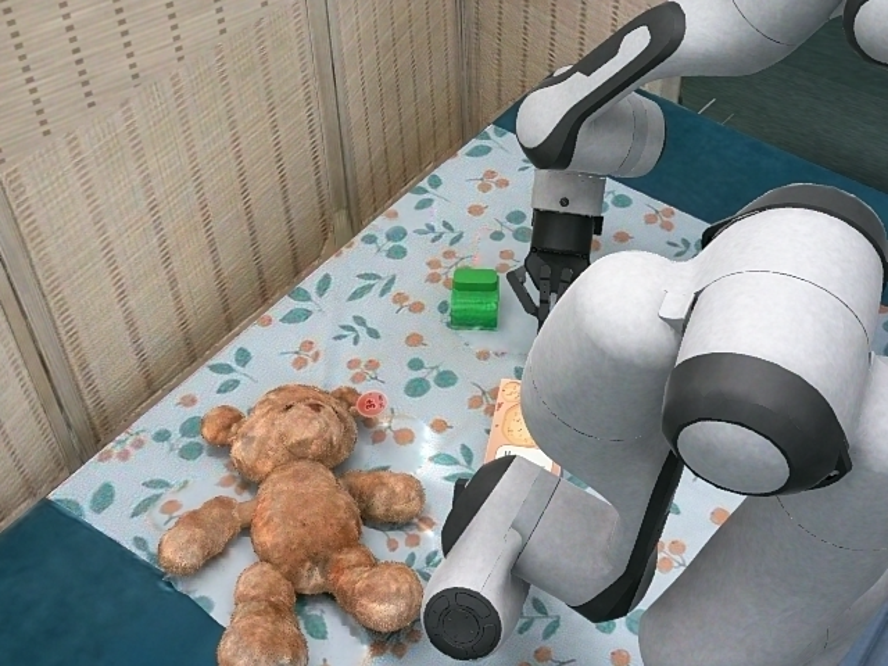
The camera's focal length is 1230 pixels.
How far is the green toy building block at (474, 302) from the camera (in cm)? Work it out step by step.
Physical size ≈ 8.3 cm
Edges: (474, 329), (476, 269)
Size in pixels = √((476 - 474)² + (329 - 269)²) = 60 px
Distance = focal length × physical size / size in pixels = 1230 × 8.3 / 60 = 170.2 cm
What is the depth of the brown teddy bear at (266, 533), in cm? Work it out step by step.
Physical size ≈ 30.4 cm
Edges: (168, 571), (416, 477)
Size in pixels = √((416 - 168)² + (571 - 477)²) = 265 px
Distance = focal length × physical size / size in pixels = 1230 × 30.4 / 265 = 141.1 cm
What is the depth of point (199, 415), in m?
1.60
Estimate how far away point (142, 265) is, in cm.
188.9
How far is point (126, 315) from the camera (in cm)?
193.5
